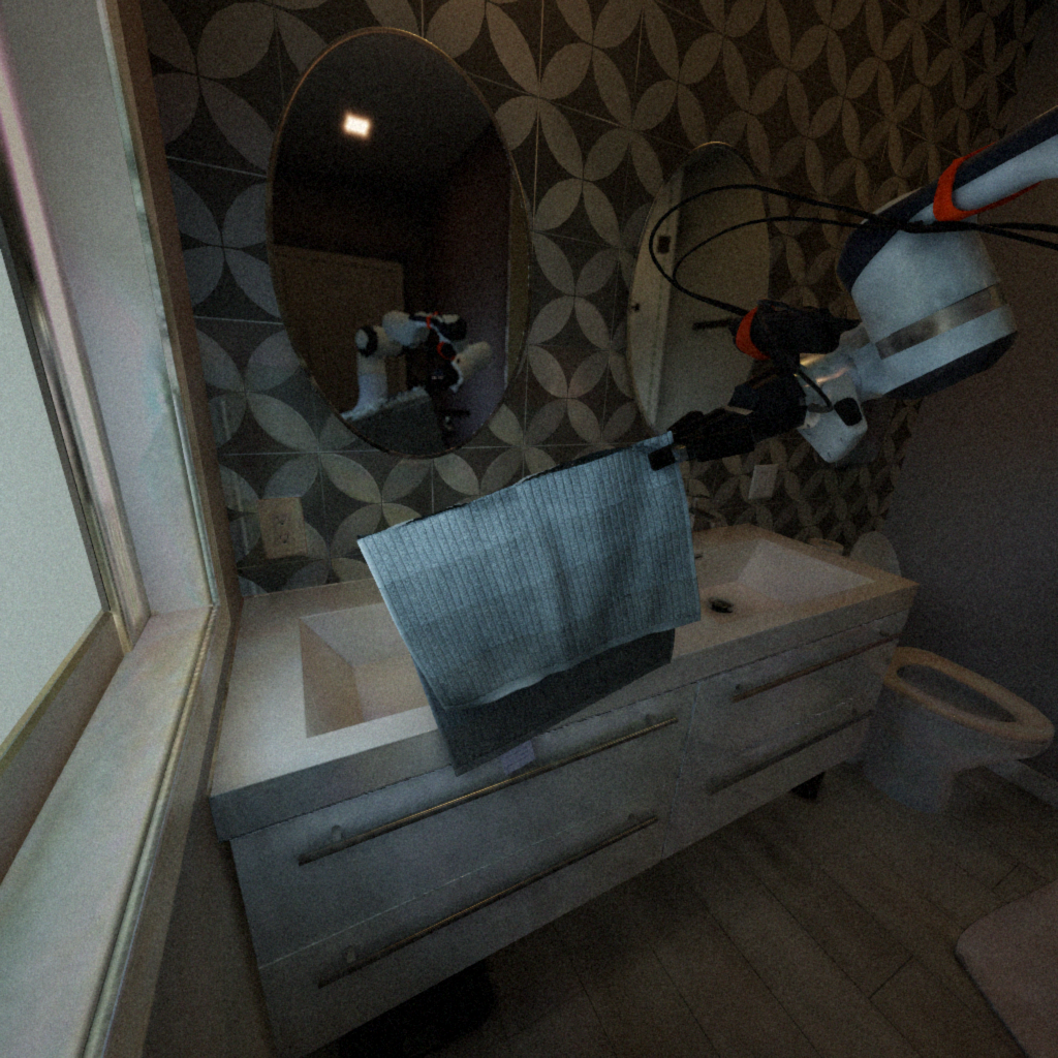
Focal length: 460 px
(1) Work out how far the towel at (568, 631) is from the camera's viewpoint.
Options: 28.7 centimetres | 57.7 centimetres | 81.7 centimetres | 40.7 centimetres
Solution: 57.7 centimetres
(2) What's the actual width of the towel at (568, 631)?
Options: 118.1 centimetres | 21.0 centimetres | 37.4 centimetres | 66.5 centimetres
Solution: 37.4 centimetres
